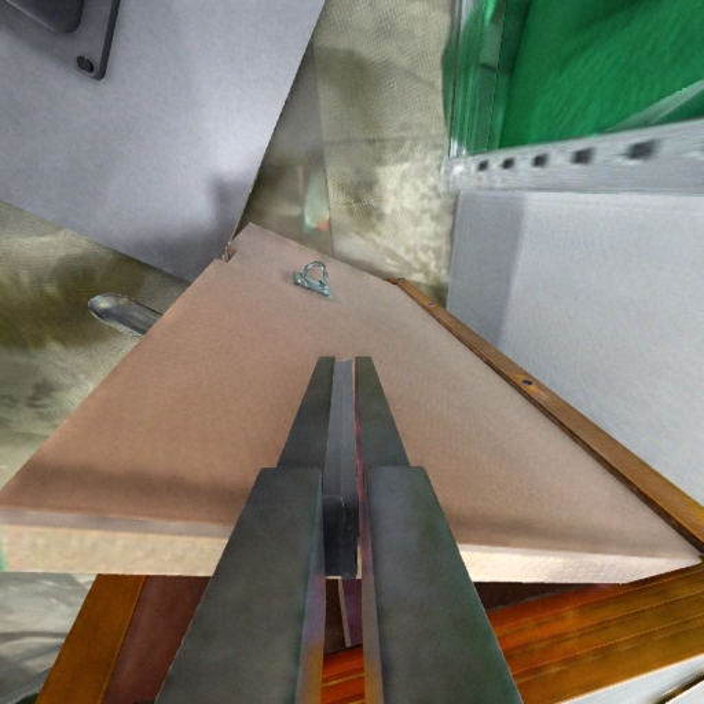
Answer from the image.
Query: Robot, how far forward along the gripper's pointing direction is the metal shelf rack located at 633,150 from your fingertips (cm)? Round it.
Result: About 14 centimeters.
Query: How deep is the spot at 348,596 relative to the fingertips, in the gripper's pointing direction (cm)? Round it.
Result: About 10 centimeters.
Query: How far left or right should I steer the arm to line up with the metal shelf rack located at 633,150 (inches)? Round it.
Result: 7 inches to the right.
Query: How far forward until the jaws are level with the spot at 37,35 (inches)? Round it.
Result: About 10 inches.
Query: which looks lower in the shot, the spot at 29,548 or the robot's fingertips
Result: The spot at 29,548.
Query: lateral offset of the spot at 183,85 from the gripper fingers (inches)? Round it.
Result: 6 inches to the left.
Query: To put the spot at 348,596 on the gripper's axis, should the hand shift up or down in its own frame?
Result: Down.
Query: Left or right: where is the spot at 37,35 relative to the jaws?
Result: Left.
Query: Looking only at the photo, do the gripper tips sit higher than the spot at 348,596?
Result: Yes.
